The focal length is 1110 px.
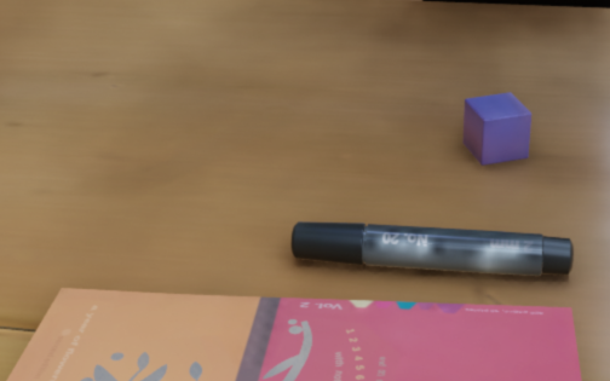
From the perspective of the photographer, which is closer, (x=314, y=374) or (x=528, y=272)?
(x=314, y=374)

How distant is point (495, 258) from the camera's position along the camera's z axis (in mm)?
513

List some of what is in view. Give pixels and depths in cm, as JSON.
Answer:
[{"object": "black marker", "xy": [447, 258], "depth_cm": 51.7}, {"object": "purple cube", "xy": [487, 128], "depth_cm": 60.6}]

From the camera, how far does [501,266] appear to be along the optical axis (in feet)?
1.689

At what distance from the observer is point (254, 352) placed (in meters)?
0.451

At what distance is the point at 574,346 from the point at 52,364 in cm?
21.0

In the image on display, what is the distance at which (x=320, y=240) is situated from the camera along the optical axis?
1.729 ft

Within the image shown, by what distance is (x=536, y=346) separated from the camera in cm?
44.5

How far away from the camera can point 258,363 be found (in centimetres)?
44.5

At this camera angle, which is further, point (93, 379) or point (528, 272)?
point (528, 272)

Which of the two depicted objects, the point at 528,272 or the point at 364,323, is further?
the point at 528,272

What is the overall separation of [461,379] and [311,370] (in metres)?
0.059

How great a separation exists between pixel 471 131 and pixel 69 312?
257 millimetres

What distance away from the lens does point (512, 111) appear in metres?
0.610

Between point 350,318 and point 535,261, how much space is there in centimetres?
9.9

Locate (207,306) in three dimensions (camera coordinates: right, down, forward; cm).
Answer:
(-4.2, 5.0, 48.2)

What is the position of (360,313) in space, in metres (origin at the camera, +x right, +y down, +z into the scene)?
(0.023, 0.052, 0.471)

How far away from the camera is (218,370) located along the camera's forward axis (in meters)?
0.442
